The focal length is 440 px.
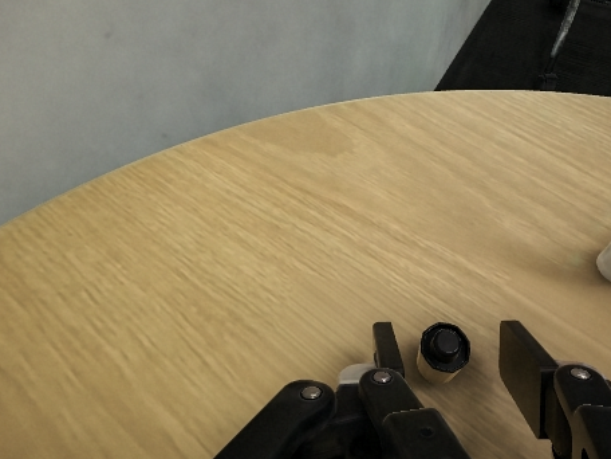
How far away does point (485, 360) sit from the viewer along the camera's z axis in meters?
0.176

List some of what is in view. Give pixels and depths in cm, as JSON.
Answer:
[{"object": "black marker cap", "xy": [434, 360], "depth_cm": 16.0}]

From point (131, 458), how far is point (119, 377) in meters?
0.031

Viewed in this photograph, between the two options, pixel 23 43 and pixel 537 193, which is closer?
pixel 537 193

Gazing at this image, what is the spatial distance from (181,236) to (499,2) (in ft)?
5.237

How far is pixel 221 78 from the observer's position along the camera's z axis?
1.360ft

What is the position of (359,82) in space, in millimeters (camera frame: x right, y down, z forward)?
(90, -240, 707)

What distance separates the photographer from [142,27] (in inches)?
12.59

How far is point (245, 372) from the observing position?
0.187 meters

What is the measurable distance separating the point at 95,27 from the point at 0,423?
0.747 feet

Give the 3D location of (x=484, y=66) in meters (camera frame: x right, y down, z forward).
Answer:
(0.538, -0.489, 1.253)

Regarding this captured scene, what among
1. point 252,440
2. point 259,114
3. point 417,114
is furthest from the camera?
point 259,114

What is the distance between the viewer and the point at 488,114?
9.66 inches

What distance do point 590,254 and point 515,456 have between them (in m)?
0.097

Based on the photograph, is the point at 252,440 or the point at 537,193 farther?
the point at 537,193

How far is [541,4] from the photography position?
138.4 cm

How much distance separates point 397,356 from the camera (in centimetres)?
13.1

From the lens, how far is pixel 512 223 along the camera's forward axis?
207 millimetres
